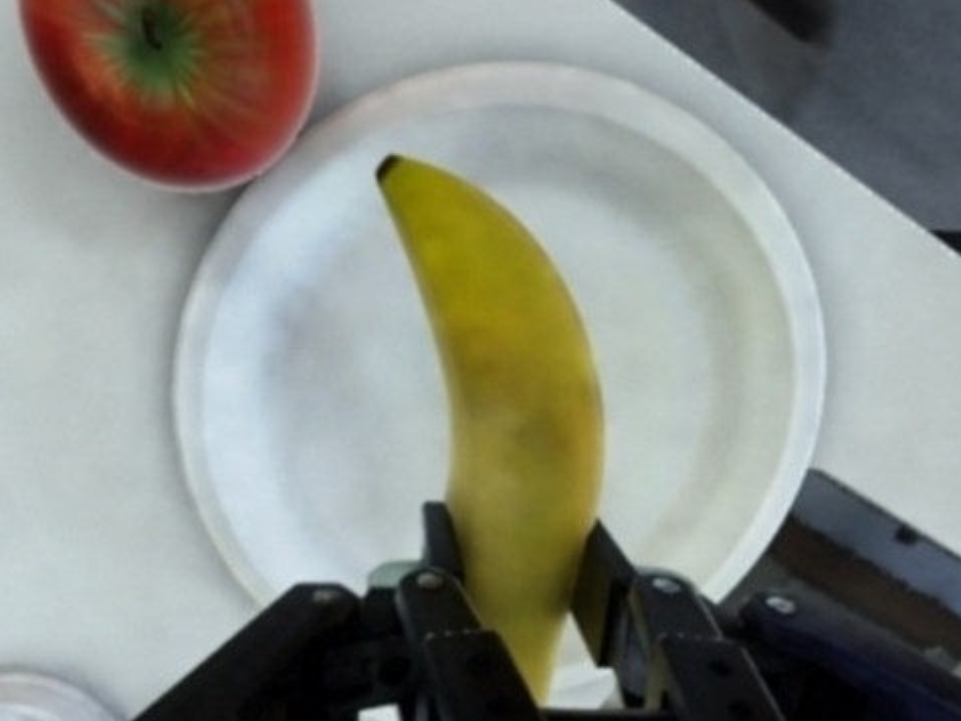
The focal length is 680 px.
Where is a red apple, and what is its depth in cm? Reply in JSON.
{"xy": [180, 7], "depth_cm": 14.9}
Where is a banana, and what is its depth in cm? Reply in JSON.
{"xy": [507, 360], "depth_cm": 13.7}
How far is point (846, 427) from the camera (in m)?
0.26
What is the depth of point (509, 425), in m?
0.14
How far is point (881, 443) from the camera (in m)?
0.27
